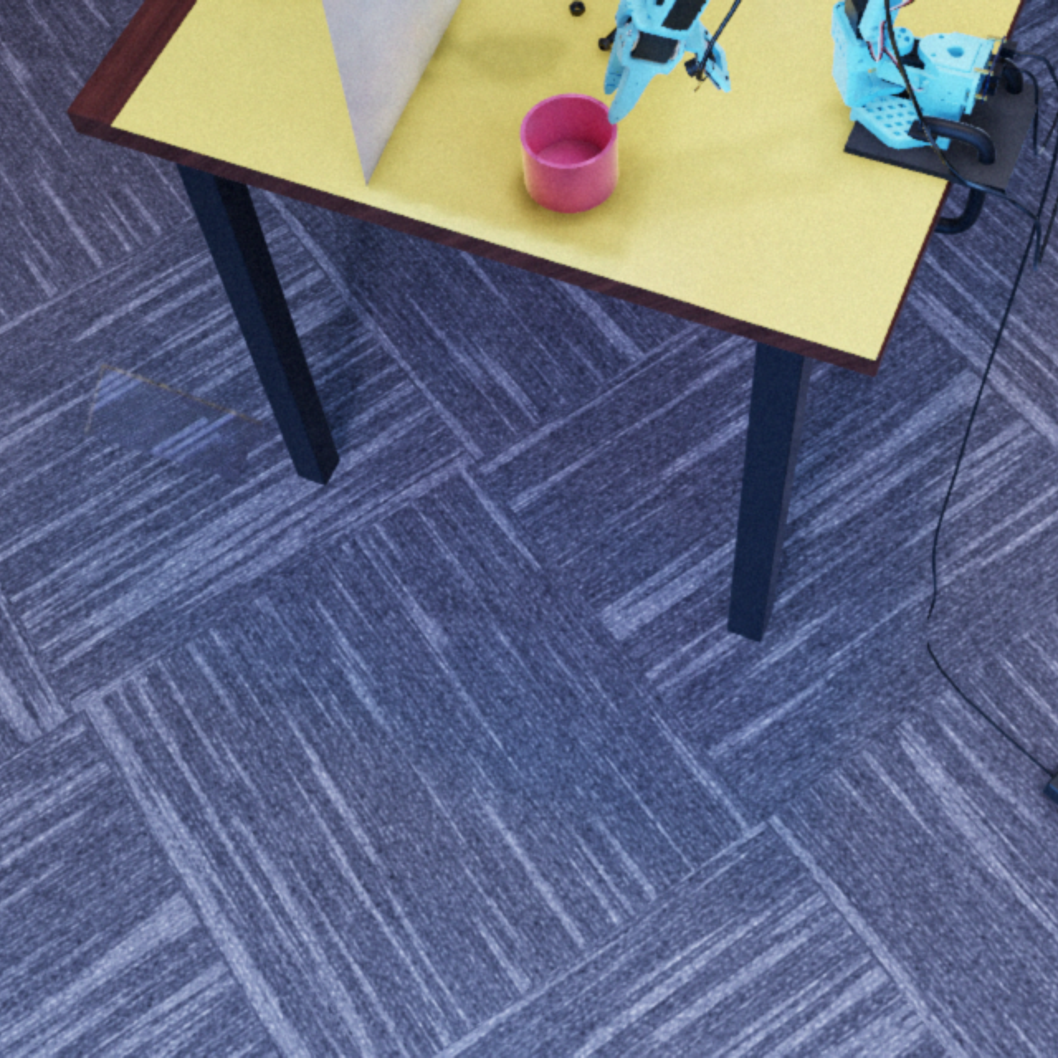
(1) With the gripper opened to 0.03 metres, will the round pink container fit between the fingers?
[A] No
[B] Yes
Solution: A
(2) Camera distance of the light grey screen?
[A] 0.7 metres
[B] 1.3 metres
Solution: B
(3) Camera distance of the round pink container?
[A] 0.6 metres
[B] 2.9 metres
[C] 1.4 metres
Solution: C
